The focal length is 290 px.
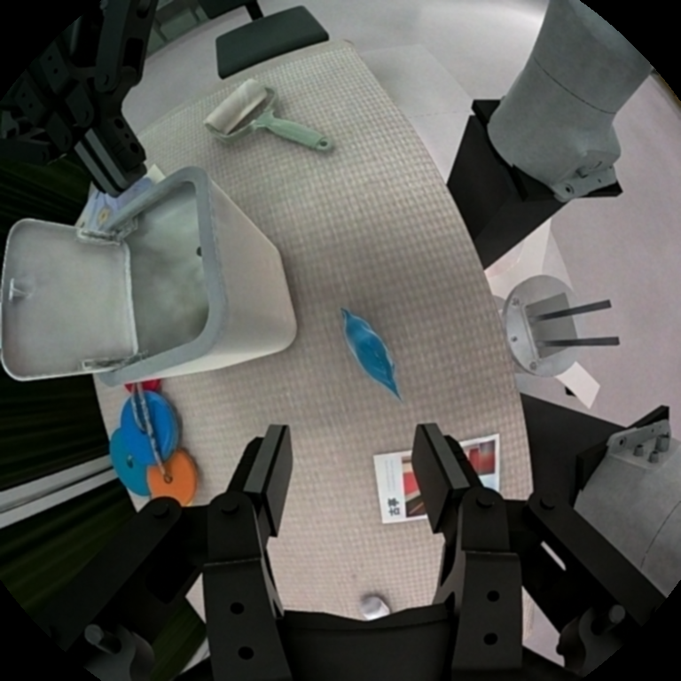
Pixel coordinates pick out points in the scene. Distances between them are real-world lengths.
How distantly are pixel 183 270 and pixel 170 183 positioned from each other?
16.2 cm

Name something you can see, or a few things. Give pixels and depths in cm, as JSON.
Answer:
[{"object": "white bin", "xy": [110, 318], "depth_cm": 17.4}, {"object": "lint roller", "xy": [240, 107], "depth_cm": 30.7}]

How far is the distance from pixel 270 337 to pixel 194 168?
146 millimetres

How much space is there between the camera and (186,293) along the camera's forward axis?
0.318 metres

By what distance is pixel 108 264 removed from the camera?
0.177 meters

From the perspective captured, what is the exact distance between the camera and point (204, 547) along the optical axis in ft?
0.178

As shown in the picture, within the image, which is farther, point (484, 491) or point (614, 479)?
point (614, 479)

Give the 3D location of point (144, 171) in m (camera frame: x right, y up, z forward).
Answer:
(-0.099, 0.085, 0.103)

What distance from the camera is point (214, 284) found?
0.150 m

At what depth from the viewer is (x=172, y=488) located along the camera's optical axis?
0.301 m

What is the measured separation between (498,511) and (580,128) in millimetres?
346

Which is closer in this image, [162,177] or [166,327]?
[166,327]

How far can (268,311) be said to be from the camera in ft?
0.729

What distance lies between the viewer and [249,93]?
11.78 inches

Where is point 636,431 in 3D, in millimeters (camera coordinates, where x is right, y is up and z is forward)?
(401, -123, 224)

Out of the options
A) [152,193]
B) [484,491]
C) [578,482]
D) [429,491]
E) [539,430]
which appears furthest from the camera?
[539,430]

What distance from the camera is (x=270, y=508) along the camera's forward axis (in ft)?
0.226

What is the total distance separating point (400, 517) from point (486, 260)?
60.4 centimetres
